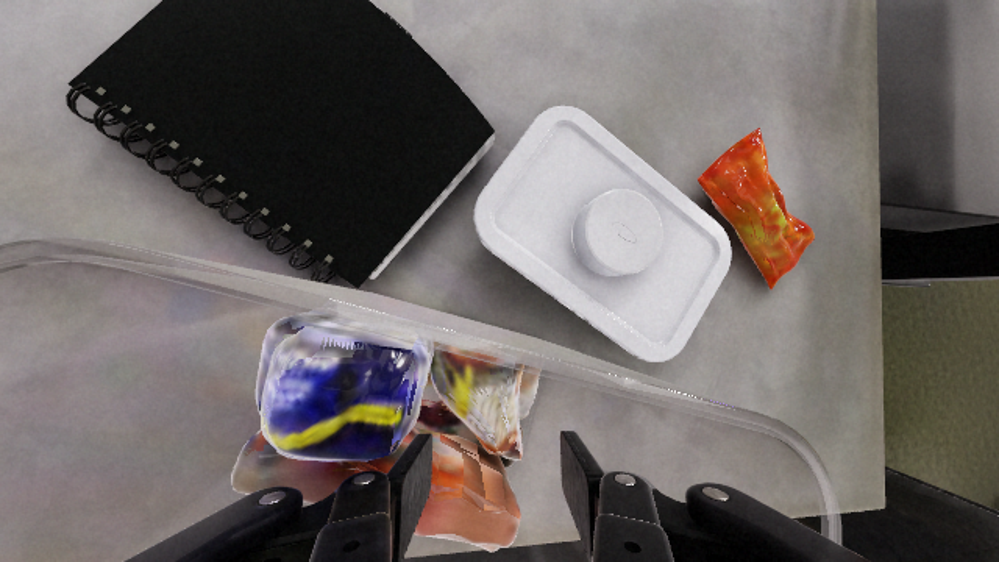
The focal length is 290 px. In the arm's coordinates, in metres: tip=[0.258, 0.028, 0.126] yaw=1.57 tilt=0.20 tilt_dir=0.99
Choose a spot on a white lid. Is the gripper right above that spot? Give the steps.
White lid: pixel (623, 238)
Spot straight below the gripper: (487, 421)
Gap right in the image ≈ 0.079 m
Gap up in the image ≈ 0.096 m
Image right, in the arm's axes = (cos(yaw), sin(yaw)) = (cos(1.57), sin(1.57)) = (0.001, 1.000)
Image up, in the arm's axes = (-sin(yaw), cos(yaw)) = (-1.000, 0.001)
Move = gap right · image right + gap up · image up = 0.079 · (0.001, 1.000) + 0.096 · (-1.000, 0.001) = (-0.096, 0.079) m
New position = tip + move = (0.258, 0.028) + (-0.096, 0.079) = (0.162, 0.107) m
Length of the move = √((-0.096)² + 0.079²) = 0.124 m
Lined up (within 0.02 m)? 0.124 ≥ 0.02, so no
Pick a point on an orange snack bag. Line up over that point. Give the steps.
Orange snack bag: pixel (751, 188)
Spot straight below the gripper: (487, 421)
Gap right in the image ≈ 0.193 m
Gap up in the image ≈ 0.139 m
Image right, in the arm's axes = (cos(yaw), sin(yaw)) = (cos(1.57), sin(1.57)) = (0.001, 1.000)
Image up, in the arm's axes = (-sin(yaw), cos(yaw)) = (-1.000, 0.001)
Move = gap right · image right + gap up · image up = 0.193 · (0.001, 1.000) + 0.139 · (-1.000, 0.001) = (-0.139, 0.193) m
New position = tip + move = (0.258, 0.028) + (-0.139, 0.193) = (0.119, 0.221) m
Length of the move = √((-0.139)² + 0.193²) = 0.238 m
Lined up already (within 0.02 m)? 0.238 ≥ 0.02, so no
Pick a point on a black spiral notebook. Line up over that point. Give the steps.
Black spiral notebook: pixel (367, 180)
Spot straight below the gripper: (487, 421)
Gap right in the image ≈ -0.066 m
Gap up in the image ≈ 0.131 m
Image right, in the arm's axes = (cos(yaw), sin(yaw)) = (cos(1.57), sin(1.57)) = (0.001, 1.000)
Image up, in the arm's axes = (-sin(yaw), cos(yaw)) = (-1.000, 0.001)
Move = gap right · image right + gap up · image up = -0.066 · (0.001, 1.000) + 0.131 · (-1.000, 0.001) = (-0.131, -0.066) m
New position = tip + move = (0.258, 0.028) + (-0.131, -0.066) = (0.127, -0.038) m
Length of the move = √((-0.131)² + (-0.066)²) = 0.147 m
Lined up already (within 0.02 m)? 0.147 ≥ 0.02, so no
